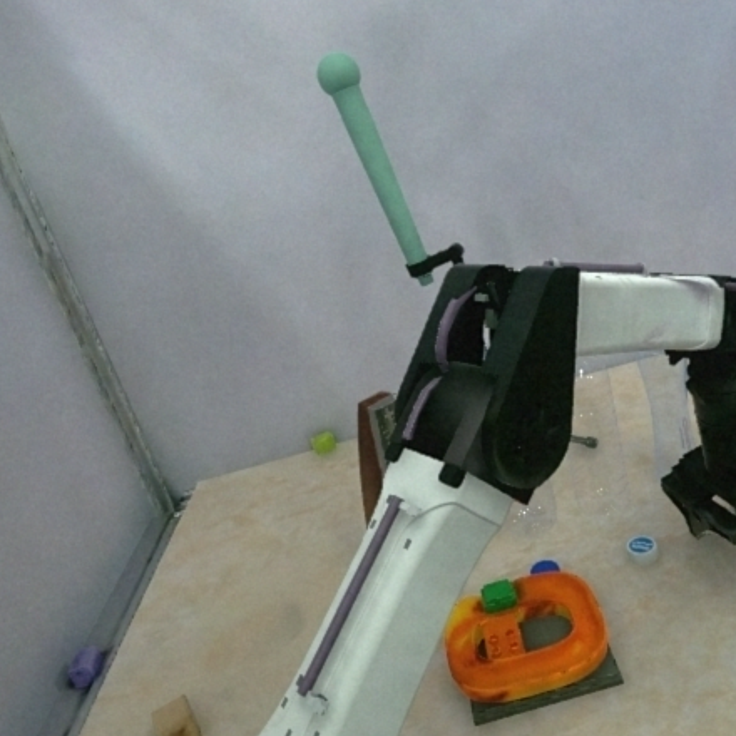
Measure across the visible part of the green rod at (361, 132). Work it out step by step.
Actual span ≈ 25.5 cm
Endpoints: (320, 60), (438, 265)
Span in the image = sqrt((438 - 320)^2 + (265 - 60)^2) = 237 px
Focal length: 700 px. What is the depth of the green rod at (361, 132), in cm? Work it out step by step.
Distance = focal length * actual span / span in the image = 700 * 25.5 / 237 = 75.3 cm
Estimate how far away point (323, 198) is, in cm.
100.4
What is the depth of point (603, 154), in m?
1.040
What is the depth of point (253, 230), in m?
1.005
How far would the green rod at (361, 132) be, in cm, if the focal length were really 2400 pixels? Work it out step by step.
Distance = focal length * actual span / span in the image = 2400 * 25.5 / 237 = 258.2 cm
